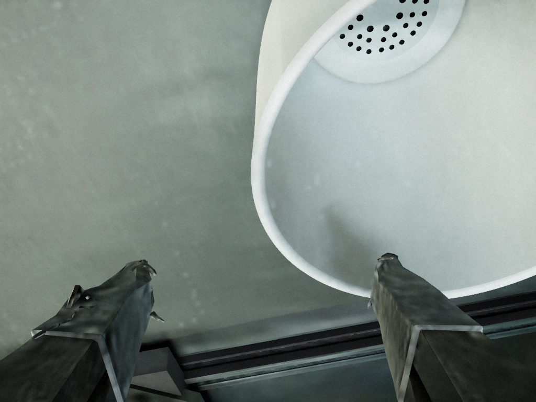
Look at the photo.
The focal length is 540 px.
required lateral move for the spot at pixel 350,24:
right
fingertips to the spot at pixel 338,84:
14.3 cm
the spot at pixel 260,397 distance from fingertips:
36.0 cm
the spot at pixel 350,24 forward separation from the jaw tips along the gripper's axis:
14.3 cm
